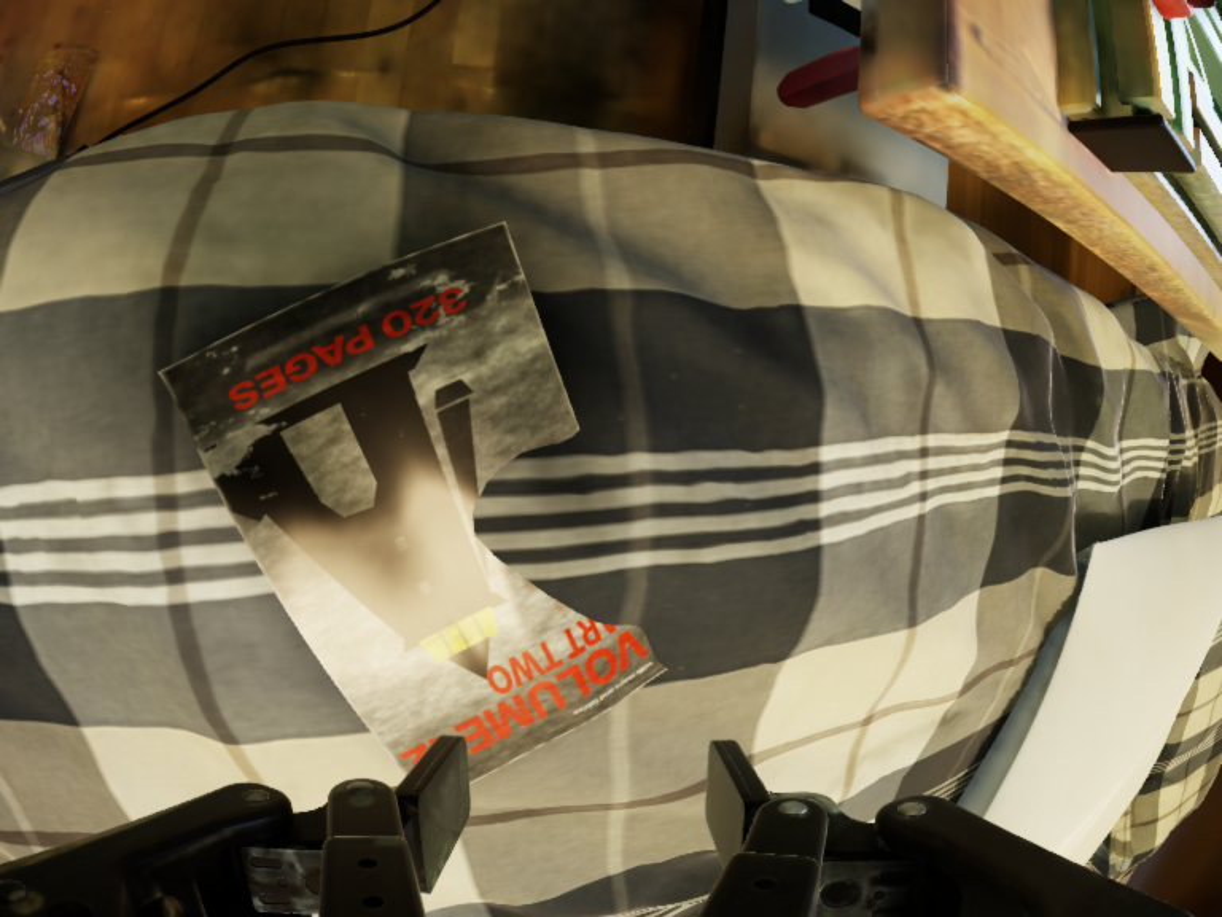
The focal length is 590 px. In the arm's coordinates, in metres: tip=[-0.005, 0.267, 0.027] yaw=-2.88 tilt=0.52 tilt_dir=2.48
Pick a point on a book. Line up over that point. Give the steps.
Book: at (360, 553)
Where the gripper would land: (527, 631)
Gap right in the picture ≈ -0.048 m
Gap up in the picture ≈ 0.036 m
Picture right, in the arm's axes = (cos(yaw), sin(yaw)) = (cos(-2.88), sin(-2.88)) = (-0.966, -0.259)
Picture up, in the arm's axes = (-sin(yaw), cos(yaw)) = (0.259, -0.966)
Move = gap right · picture right + gap up · picture up = -0.048 · (-0.966, -0.259) + 0.036 · (0.259, -0.966) = (0.056, -0.022) m
New position = tip + move = (-0.005, 0.267) + (0.056, -0.022) = (0.051, 0.245) m
Length of the move = √(0.056² + (-0.022)²) = 0.060 m
Lined up already (within 0.02 m)? 0.060 ≥ 0.02, so no
